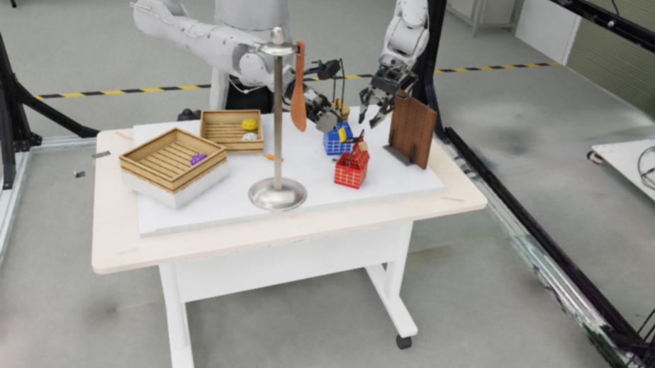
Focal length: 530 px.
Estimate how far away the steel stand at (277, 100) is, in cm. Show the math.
Real span ≈ 44.9 cm
Edge pixels: (277, 26), (277, 212)
Apparent span = 212 - 26 = 186 px
Distance from the camera = focal length · real span / apparent span = 530 · 44.9 / 186 = 127.9 cm
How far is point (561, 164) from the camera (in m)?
2.900
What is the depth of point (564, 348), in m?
1.855
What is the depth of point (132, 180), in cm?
129.5
